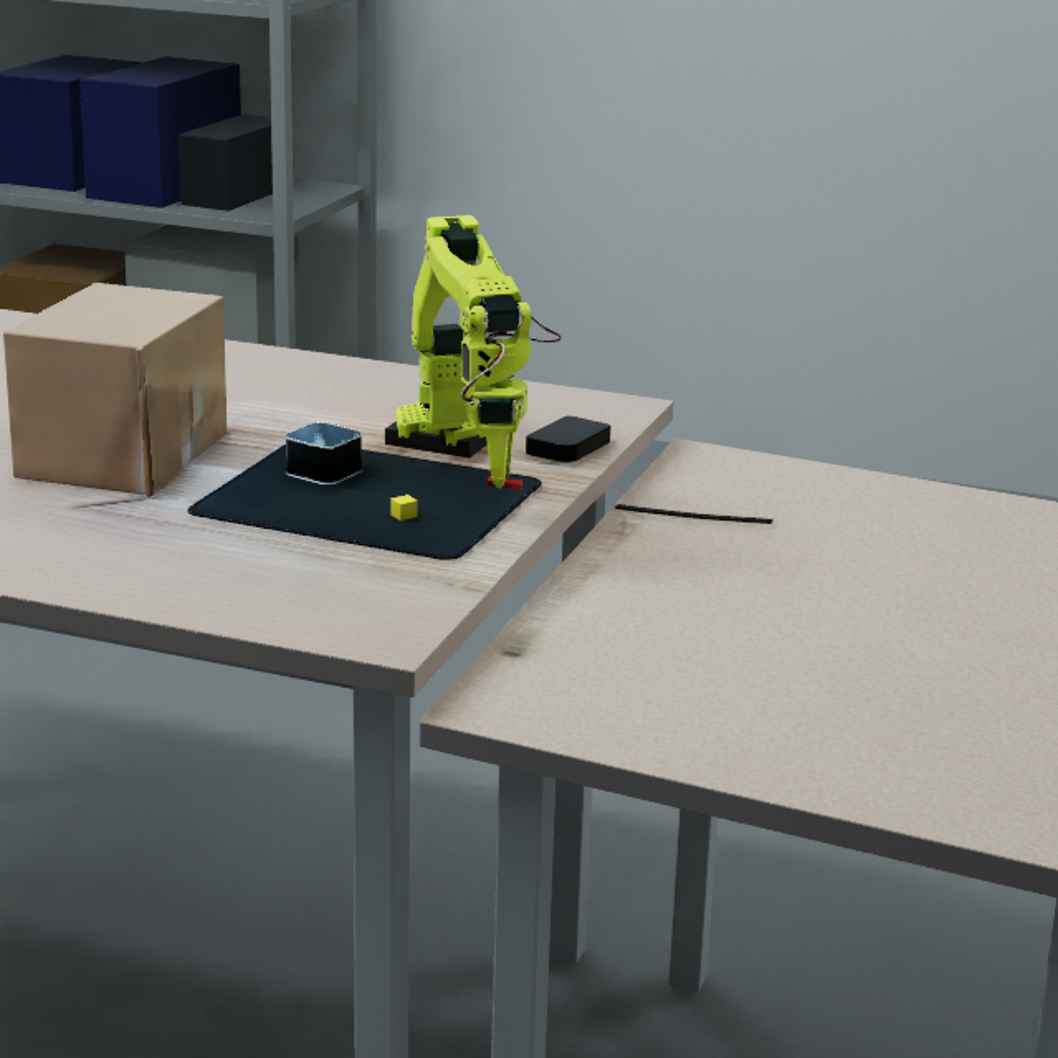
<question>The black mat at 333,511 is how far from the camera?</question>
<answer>Approx. 2.01 meters</answer>
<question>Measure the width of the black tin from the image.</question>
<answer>Approx. 0.08 meters</answer>
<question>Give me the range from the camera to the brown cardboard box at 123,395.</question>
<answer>Approx. 2.01 meters</answer>
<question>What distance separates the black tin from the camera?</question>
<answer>Approx. 2.07 meters</answer>
